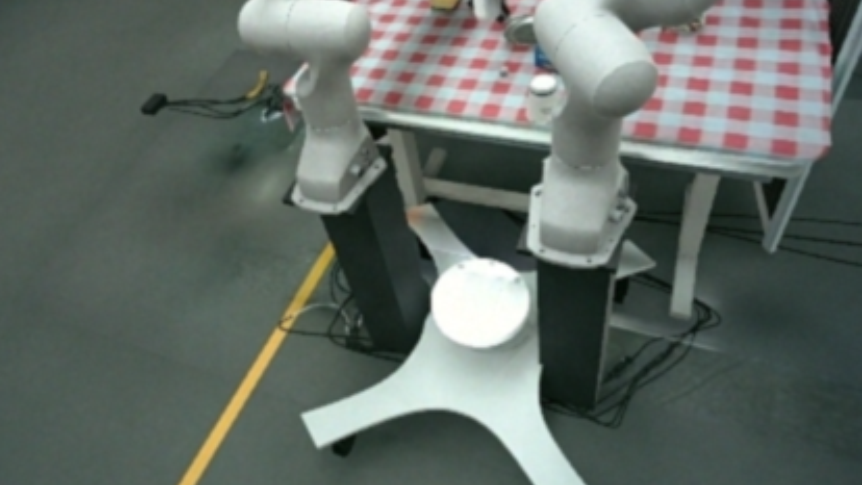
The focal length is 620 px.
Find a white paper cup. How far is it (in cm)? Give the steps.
Pixel: (540, 115)
Endpoints: (540, 124), (545, 73)
Span in the image = sqrt((545 - 540)^2 + (124 - 73)^2) = 51 px
Actual span: about 10.7 cm
Depth = focal length * actual span / span in the image = 620 * 10.7 / 51 = 130.1 cm
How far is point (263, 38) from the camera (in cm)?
108.7
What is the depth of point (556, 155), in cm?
103.0
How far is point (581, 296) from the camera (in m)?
1.243
